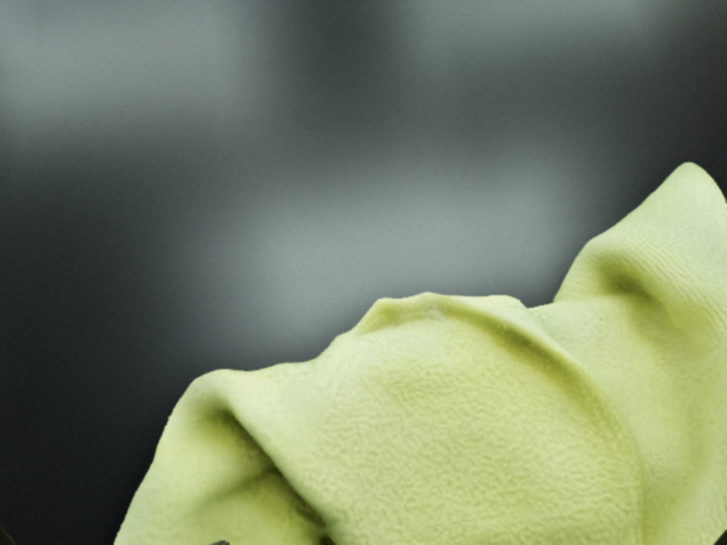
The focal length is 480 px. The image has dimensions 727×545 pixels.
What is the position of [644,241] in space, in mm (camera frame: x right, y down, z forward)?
(114, -13, 192)

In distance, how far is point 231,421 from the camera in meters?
0.170

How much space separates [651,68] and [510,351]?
20.8 cm

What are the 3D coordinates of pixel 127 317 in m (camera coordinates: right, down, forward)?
(-0.108, 0.021, 0.217)

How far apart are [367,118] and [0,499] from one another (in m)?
0.238

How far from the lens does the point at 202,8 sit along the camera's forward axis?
29.0 cm

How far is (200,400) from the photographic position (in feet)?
0.564

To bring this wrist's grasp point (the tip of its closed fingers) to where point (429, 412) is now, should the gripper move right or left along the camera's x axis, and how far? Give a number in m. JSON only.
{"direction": "right", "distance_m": 0.026}

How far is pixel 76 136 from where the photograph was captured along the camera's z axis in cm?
25.5

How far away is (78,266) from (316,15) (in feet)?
0.643

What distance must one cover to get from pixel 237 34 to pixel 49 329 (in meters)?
0.192

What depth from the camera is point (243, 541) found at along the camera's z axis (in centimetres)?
17.4

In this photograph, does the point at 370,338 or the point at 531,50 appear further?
the point at 531,50

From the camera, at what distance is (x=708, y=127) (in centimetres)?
25.6

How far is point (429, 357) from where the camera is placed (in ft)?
0.557

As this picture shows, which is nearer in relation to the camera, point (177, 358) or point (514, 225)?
point (177, 358)

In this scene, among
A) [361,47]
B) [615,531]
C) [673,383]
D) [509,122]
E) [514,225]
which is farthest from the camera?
[361,47]

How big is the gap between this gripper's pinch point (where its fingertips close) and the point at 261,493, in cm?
4.6

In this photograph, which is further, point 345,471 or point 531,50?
point 531,50

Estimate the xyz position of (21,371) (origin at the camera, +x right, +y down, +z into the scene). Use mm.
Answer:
(-150, 44, 208)

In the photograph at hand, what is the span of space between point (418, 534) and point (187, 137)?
21.7cm

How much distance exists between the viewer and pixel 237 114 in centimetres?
26.0

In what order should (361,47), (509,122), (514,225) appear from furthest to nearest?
(361,47) > (509,122) > (514,225)

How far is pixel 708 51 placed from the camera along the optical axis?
27.6cm

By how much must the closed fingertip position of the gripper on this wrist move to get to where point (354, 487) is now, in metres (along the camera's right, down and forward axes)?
(0.000, -0.018, 0.006)

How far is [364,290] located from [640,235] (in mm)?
119
